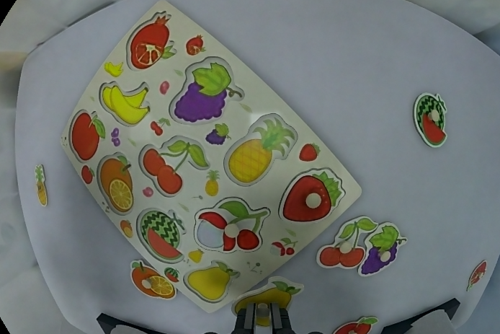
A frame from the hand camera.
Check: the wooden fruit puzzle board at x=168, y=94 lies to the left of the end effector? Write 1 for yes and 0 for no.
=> 1
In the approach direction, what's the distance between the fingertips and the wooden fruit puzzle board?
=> 2.1 cm
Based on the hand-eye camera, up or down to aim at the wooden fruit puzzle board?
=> Up
